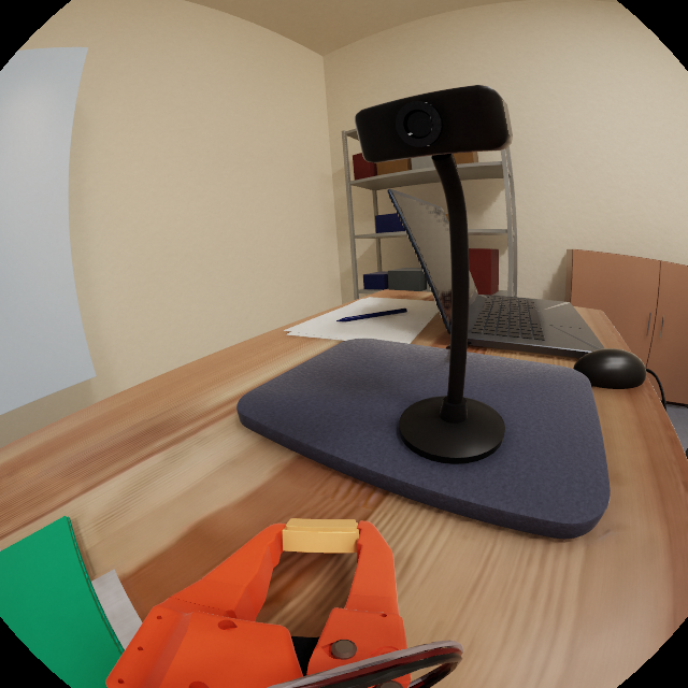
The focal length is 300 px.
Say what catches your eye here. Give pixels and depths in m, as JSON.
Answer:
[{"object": "mouse", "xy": [614, 362], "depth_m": 0.229}, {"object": "yellow toy brick", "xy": [302, 541], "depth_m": 0.104}]

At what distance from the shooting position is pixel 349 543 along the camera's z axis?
0.10 meters

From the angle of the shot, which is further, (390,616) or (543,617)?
(543,617)

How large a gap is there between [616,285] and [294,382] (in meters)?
1.91

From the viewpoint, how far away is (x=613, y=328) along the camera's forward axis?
1.306 ft

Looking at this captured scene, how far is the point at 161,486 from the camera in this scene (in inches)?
6.93

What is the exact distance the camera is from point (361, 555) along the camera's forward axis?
0.09 metres

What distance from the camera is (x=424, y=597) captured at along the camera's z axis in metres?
0.10

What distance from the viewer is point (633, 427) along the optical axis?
17.0 centimetres

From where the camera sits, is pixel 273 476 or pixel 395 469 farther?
pixel 273 476

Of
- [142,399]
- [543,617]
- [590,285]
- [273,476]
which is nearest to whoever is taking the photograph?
[543,617]

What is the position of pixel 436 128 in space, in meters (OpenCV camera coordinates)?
(0.039, -0.091, 0.101)

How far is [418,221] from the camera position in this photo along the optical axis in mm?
416

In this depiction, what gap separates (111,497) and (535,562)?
0.903ft

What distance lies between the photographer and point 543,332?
0.37m

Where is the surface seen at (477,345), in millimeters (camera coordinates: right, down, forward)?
(175, 2, 369)

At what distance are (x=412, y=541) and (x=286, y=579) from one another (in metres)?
0.07

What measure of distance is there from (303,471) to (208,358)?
0.30 m
